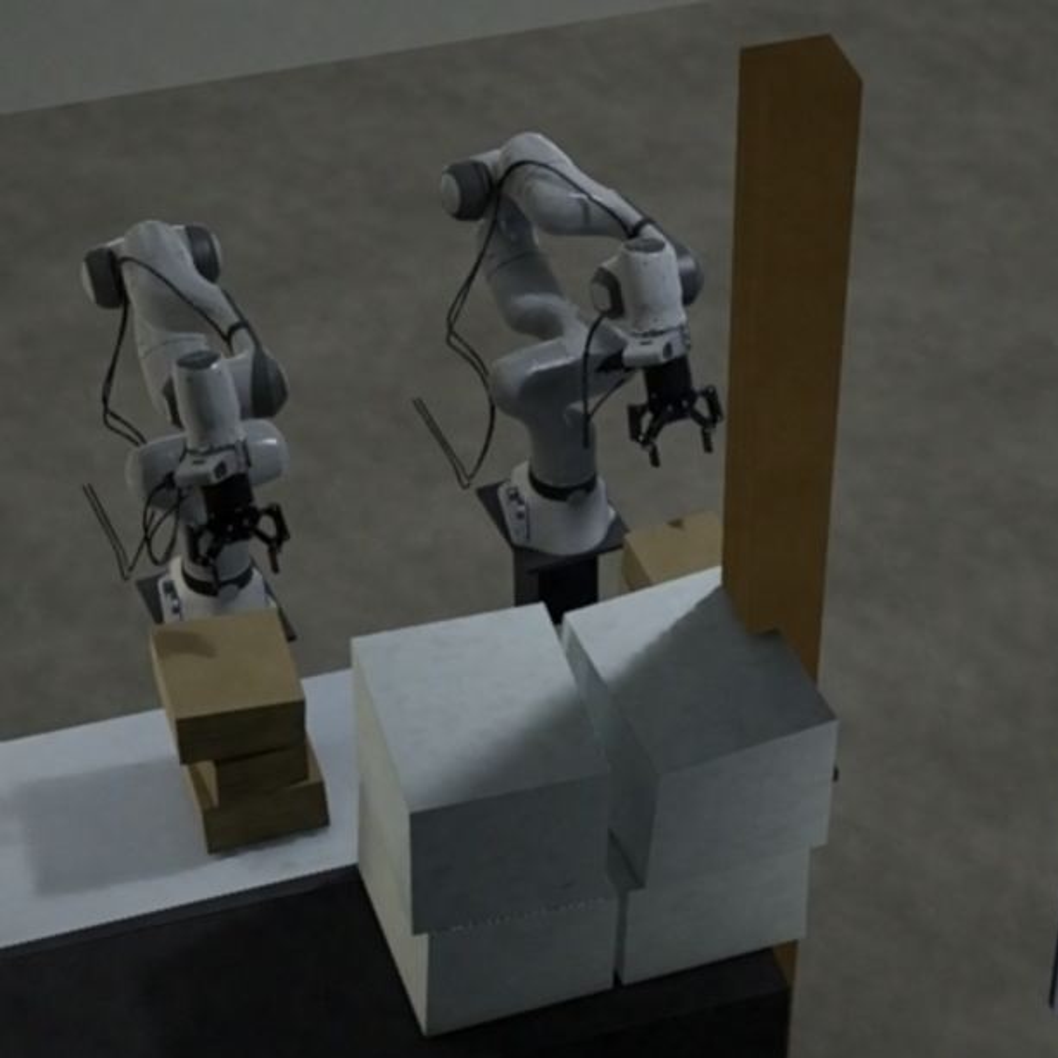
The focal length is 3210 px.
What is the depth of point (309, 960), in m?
4.76
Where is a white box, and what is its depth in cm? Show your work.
Pixel: (663, 724)
Edge pixels: (672, 581), (748, 862)
Span in pixels = sqrt((748 - 672)^2 + (862 - 581)^2) = 291 px
Real span ≈ 43.0 cm
Distance from the camera = focal length * real span / span in pixels = 3210 * 43.0 / 291 = 474.3 cm
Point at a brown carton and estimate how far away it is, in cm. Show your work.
Pixel: (245, 658)
Edge pixels: (160, 696), (296, 671)
Span in pixels = sqrt((296 - 160)^2 + (696 - 671)^2) = 138 px
Real span ≈ 21.0 cm
Distance from the camera = focal length * real span / span in pixels = 3210 * 21.0 / 138 = 488.5 cm
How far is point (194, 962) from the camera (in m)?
4.75
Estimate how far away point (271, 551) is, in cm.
476.4
